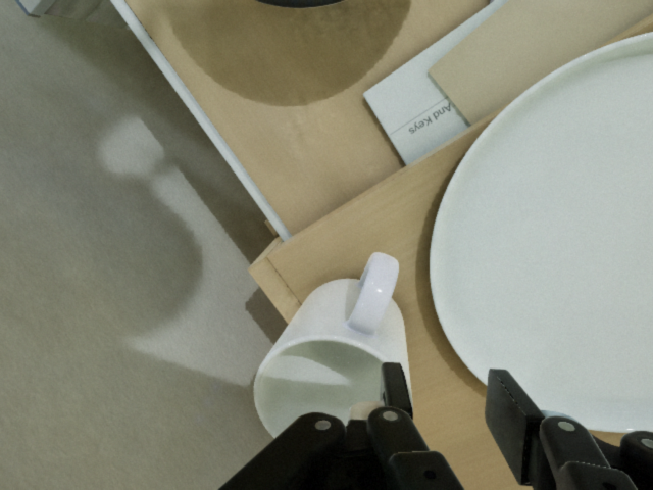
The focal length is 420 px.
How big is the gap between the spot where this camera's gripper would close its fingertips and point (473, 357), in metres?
0.161

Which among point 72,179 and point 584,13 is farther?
point 72,179

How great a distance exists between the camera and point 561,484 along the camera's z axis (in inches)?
3.54

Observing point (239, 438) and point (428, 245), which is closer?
point (428, 245)

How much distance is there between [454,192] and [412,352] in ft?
0.444

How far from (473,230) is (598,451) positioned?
192 millimetres

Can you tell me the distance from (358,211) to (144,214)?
23.3 cm

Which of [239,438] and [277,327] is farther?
[277,327]

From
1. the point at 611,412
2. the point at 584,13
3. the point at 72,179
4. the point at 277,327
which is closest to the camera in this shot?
the point at 584,13

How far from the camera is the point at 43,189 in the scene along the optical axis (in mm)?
334

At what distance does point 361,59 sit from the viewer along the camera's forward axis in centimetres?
29.5

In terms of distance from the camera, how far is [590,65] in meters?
0.228

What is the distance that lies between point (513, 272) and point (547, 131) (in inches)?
3.71

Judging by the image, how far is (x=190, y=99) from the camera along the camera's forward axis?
32.8 cm

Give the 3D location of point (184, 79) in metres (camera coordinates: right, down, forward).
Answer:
(-0.109, -0.127, 0.324)

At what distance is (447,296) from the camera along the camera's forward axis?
0.966 feet

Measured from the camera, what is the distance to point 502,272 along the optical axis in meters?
0.284

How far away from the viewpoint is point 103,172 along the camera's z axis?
1.306 ft

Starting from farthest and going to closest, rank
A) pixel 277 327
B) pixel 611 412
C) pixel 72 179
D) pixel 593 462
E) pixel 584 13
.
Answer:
pixel 277 327 → pixel 72 179 → pixel 611 412 → pixel 584 13 → pixel 593 462

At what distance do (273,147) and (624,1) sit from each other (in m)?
0.247

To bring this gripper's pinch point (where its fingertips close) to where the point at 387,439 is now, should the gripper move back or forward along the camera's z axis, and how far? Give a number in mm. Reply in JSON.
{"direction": "back", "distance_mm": 57}

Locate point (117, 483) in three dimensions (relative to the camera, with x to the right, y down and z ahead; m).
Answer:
(-0.132, 0.151, 0.269)

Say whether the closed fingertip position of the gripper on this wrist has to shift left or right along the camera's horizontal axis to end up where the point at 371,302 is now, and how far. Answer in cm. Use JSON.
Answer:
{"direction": "left", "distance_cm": 2.1}

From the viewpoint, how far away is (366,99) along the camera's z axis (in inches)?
11.71

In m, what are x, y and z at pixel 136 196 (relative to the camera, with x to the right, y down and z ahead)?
(-0.187, -0.048, 0.418)

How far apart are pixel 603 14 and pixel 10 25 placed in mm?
487

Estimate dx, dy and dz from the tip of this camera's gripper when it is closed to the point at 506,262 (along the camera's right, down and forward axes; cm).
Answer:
(7.9, -4.2, 12.3)
